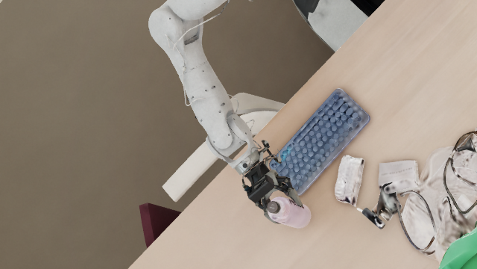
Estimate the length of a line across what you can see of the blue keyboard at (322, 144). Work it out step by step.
Physical size ≈ 12.9 cm
Edge pixels: (302, 125), (336, 157)
Size in the image = √((336 - 302)² + (157 - 125)²) = 47 px
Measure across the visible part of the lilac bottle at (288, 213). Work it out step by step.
Physical size ≈ 6.1 cm
Edge pixels: (285, 224), (293, 201)
Size in the image = √((293 - 285)² + (224 - 201)²) = 24 px
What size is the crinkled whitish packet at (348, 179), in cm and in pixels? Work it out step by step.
Physical size ≈ 11.6 cm
Edge pixels: (344, 202), (353, 157)
Size in the image = √((353 - 344)² + (202 - 157)²) = 46 px
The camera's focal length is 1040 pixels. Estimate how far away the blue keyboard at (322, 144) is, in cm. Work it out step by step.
Depth = focal length · physical size / size in the image = 1040 · 12.9 / 47 = 285.4 cm
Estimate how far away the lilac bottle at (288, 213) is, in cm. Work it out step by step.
Depth = focal length · physical size / size in the image = 1040 · 6.1 / 24 = 264.3 cm
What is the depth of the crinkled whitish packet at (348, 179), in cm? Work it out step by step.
Depth = focal length · physical size / size in the image = 1040 · 11.6 / 46 = 262.3 cm
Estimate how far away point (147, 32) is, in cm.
399.0
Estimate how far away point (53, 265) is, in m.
3.965
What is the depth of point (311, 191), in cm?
270.9
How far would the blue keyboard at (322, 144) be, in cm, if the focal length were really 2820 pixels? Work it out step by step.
Depth = focal length · physical size / size in the image = 2820 · 12.9 / 47 = 774.0 cm
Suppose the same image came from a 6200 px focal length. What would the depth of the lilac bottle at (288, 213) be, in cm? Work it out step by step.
Depth = focal length · physical size / size in the image = 6200 · 6.1 / 24 = 1575.8 cm
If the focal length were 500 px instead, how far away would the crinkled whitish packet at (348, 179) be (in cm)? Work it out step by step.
Depth = focal length · physical size / size in the image = 500 · 11.6 / 46 = 126.1 cm
